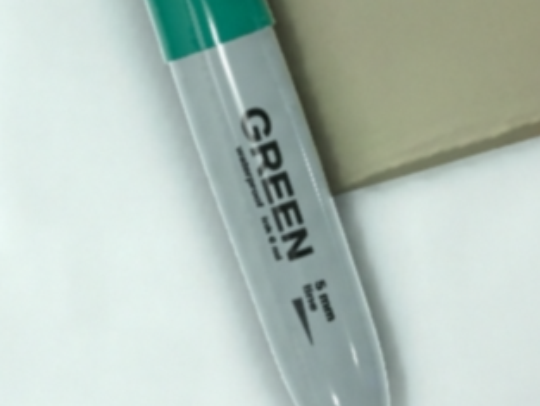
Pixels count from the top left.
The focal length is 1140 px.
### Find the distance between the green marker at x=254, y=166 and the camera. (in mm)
218 millimetres

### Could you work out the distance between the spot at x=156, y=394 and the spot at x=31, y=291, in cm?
3.4 centimetres

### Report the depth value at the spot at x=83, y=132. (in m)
0.232 metres

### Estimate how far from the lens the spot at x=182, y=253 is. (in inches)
9.3 inches

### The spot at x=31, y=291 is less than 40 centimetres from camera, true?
yes

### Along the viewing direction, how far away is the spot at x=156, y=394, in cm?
23.8 centimetres

